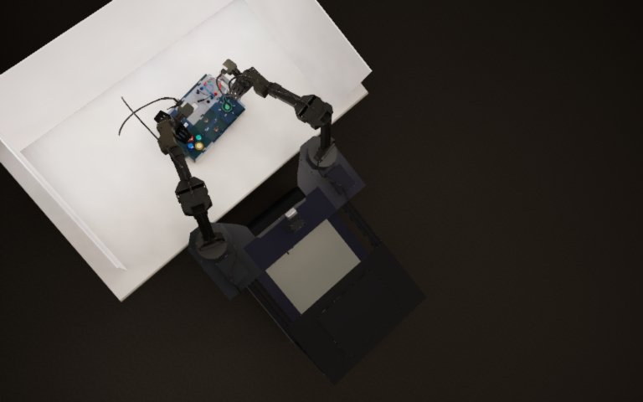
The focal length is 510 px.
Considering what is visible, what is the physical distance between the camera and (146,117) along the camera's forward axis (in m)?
2.128

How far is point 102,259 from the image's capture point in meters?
2.045

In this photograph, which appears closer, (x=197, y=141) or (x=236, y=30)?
(x=197, y=141)

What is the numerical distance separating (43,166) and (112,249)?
0.426 m

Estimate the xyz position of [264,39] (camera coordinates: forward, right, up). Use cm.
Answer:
(227.3, -25.4, 72.6)

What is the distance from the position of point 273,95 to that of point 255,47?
53.1 centimetres

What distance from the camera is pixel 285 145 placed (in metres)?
2.258

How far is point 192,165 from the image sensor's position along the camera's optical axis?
2157 mm

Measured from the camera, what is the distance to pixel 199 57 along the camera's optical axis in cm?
219.9

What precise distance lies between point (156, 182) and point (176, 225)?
0.196m

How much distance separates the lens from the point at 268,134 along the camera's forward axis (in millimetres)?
2243

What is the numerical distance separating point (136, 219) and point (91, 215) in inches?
6.73

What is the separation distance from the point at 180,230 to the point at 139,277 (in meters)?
0.249

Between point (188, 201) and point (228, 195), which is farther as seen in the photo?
point (228, 195)

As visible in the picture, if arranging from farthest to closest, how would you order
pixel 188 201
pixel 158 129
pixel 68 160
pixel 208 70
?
pixel 208 70
pixel 68 160
pixel 158 129
pixel 188 201

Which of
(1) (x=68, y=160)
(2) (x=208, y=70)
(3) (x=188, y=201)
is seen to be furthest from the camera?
(2) (x=208, y=70)

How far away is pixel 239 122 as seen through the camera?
7.277 ft

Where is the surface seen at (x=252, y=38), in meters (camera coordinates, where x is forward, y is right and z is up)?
(2.261, -0.309, 0.729)

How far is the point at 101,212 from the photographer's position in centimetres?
205.8

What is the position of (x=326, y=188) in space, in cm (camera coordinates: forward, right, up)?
(218.2, 2.4, 5.6)

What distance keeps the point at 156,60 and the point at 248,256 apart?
92.3cm

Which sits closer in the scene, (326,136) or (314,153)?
(326,136)

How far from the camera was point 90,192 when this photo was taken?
2054 millimetres
